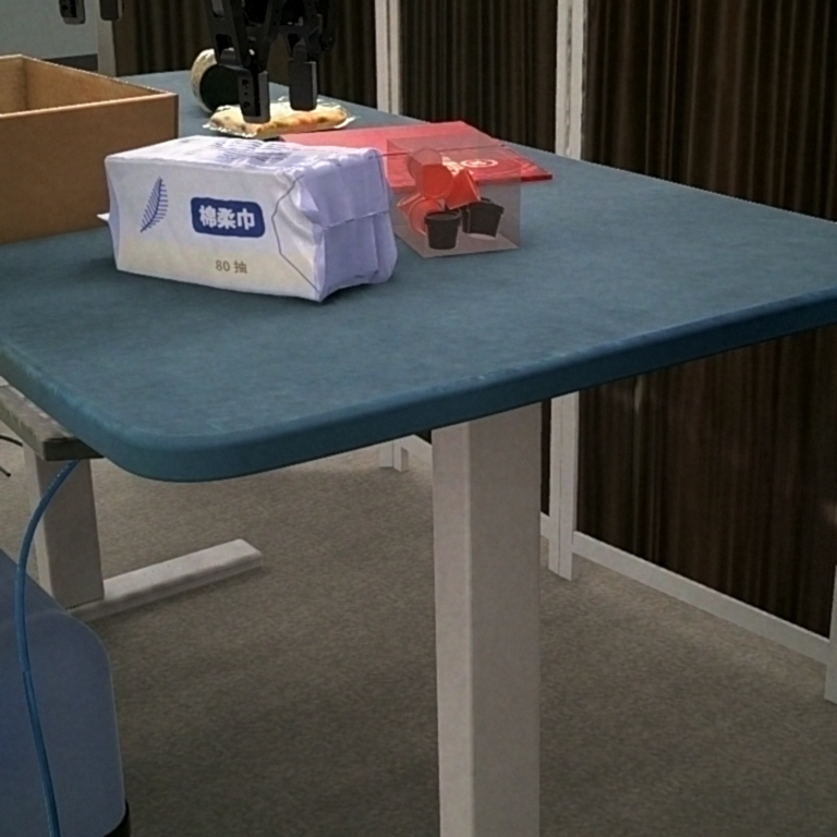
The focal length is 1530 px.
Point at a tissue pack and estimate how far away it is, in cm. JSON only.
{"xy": [342, 208], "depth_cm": 113.8}
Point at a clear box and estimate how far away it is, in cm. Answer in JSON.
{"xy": [473, 186], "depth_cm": 124.5}
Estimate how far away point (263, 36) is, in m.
1.11
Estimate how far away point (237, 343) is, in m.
1.06
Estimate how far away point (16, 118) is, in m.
1.29
